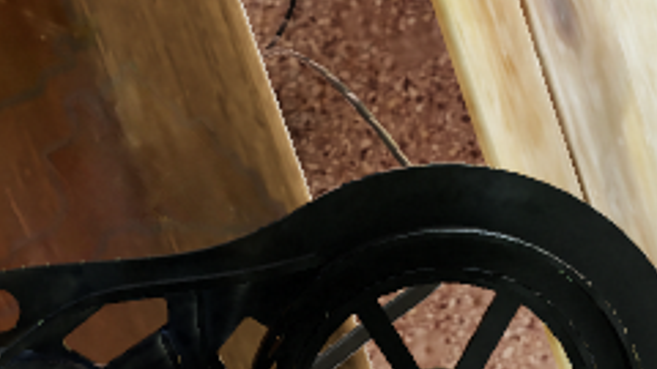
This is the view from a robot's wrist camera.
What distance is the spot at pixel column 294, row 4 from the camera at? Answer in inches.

It's roughly 40.2 inches from the lens.

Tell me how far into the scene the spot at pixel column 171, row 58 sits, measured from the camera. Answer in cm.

29.2 centimetres, roughly.

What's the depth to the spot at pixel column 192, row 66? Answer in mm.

About 293 millimetres.

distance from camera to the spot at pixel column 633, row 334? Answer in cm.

That's 22.2 centimetres.

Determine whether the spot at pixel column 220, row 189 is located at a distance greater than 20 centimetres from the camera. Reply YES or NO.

YES.

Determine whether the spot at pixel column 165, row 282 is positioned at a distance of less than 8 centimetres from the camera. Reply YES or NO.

NO.

